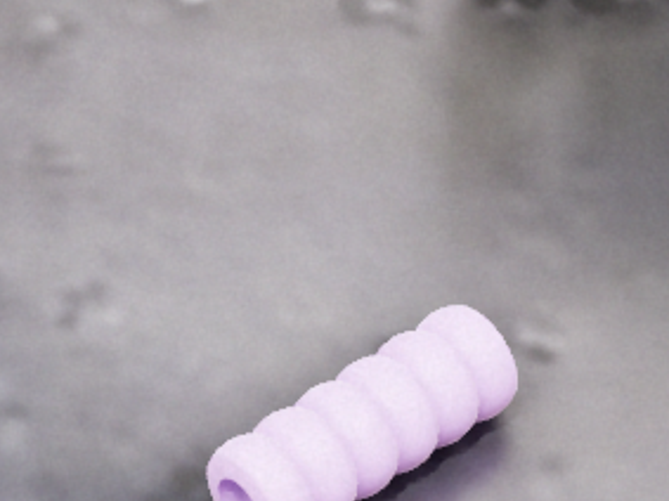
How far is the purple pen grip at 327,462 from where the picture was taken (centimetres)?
It's about 42.0 cm away.
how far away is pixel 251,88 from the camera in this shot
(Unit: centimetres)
It's about 47.4 cm away.
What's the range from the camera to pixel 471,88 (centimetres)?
About 47.6 cm from the camera.
